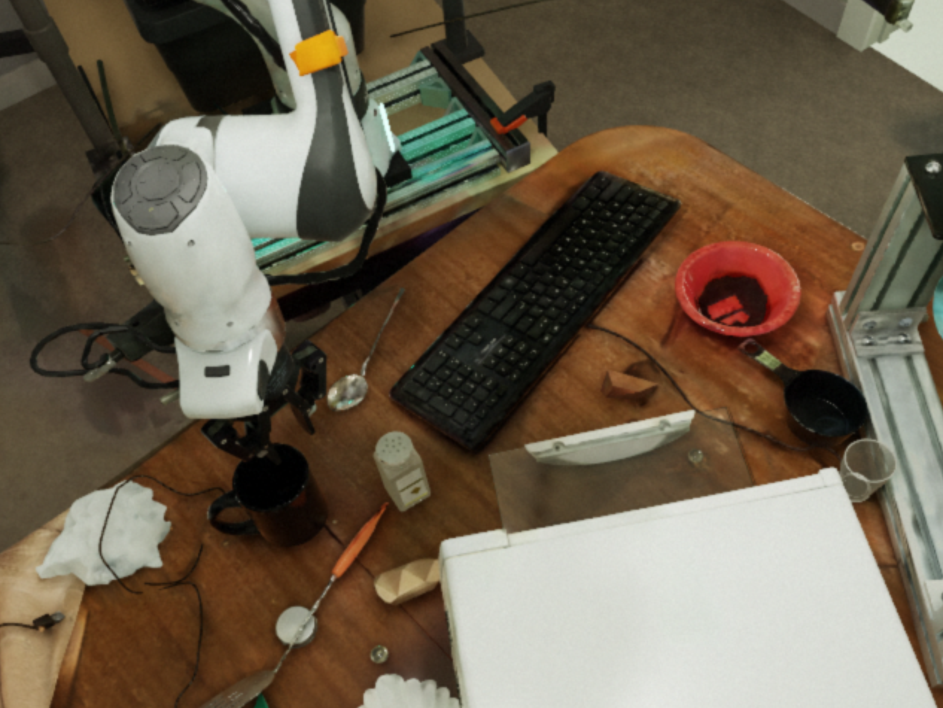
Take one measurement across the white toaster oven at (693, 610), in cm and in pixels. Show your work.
True size ~ 35.1 cm
Endpoints: (452, 656), (881, 575)
Size in the image = sqrt((881 - 452)**2 + (656 - 575)**2) = 437 px
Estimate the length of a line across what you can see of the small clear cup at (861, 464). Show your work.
True size ~ 5.4 cm
Endpoints: (847, 447), (880, 487)
Size in the image = sqrt((880 - 847)**2 + (487 - 447)**2) = 52 px
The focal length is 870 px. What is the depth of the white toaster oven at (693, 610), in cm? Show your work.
Depth = focal length * true size / size in the image = 870 * 35.1 / 437 = 69.9 cm
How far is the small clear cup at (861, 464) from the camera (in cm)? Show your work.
Depth = focal length * true size / size in the image = 870 * 5.4 / 52 = 90.3 cm
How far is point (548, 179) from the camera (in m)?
1.23
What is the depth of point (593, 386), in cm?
105.4
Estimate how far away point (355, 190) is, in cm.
67.5
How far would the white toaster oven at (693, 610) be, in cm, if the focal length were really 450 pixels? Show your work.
Depth = focal length * true size / size in the image = 450 * 35.1 / 437 = 36.1 cm
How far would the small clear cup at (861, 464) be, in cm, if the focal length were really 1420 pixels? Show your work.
Depth = focal length * true size / size in the image = 1420 * 5.4 / 52 = 147.5 cm
